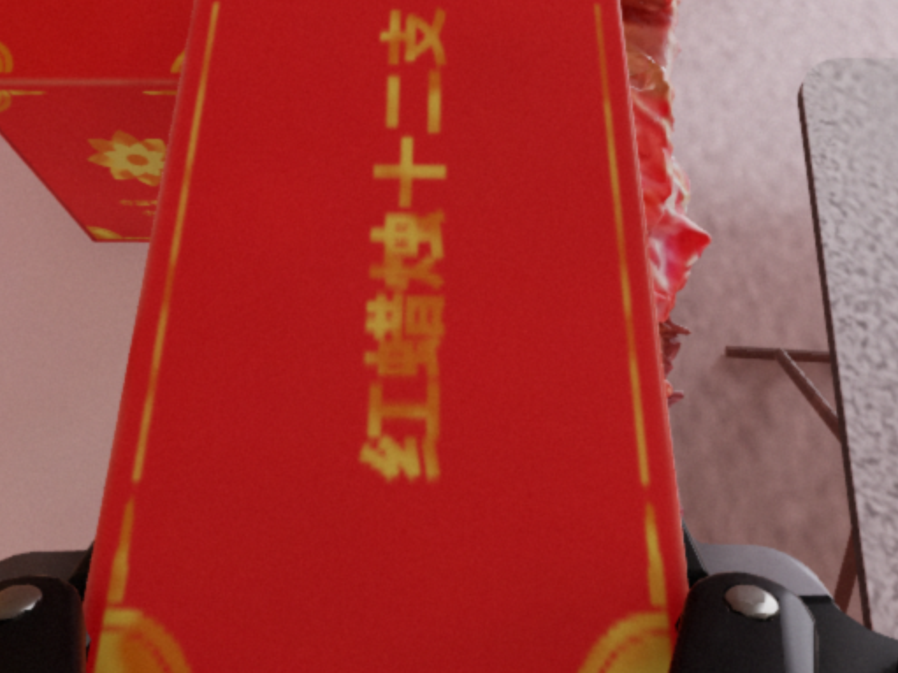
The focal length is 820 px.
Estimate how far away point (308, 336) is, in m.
0.097
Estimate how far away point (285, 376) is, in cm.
9.5
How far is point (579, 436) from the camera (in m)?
0.092
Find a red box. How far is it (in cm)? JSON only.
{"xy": [427, 461], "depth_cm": 9.0}
